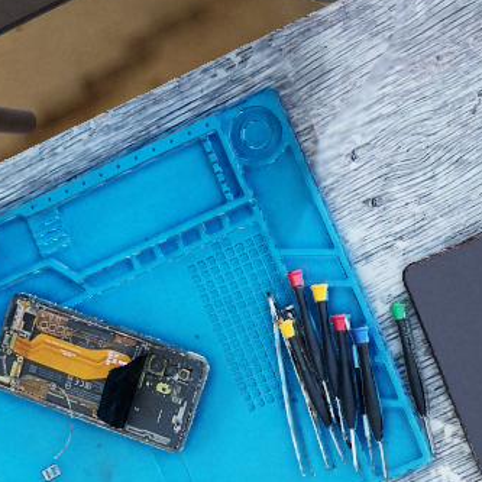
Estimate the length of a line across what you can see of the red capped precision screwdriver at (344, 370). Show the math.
Actual span ~ 11.2 cm
Endpoints: (339, 314), (354, 464)
Span in pixels = sqrt((354 - 339)**2 + (464 - 314)**2) = 151 px
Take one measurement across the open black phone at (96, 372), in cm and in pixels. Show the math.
Actual span ~ 7.8 cm
Endpoints: (80, 419), (114, 324)
Span in pixels = sqrt((114 - 80)**2 + (419 - 324)**2) = 101 px
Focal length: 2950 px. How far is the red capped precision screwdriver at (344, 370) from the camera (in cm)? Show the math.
Distance = focal length * actual span / span in pixels = 2950 * 11.2 / 151 = 218.8 cm
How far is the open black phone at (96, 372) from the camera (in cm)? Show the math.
Distance = focal length * actual span / span in pixels = 2950 * 7.8 / 101 = 227.8 cm
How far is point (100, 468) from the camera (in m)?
2.266
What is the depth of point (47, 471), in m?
2.277
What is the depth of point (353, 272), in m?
2.202
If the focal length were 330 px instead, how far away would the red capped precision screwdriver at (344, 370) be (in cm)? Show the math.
Distance = focal length * actual span / span in pixels = 330 * 11.2 / 151 = 24.5 cm
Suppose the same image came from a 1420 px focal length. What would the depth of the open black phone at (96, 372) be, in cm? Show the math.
Distance = focal length * actual span / span in pixels = 1420 * 7.8 / 101 = 109.7 cm
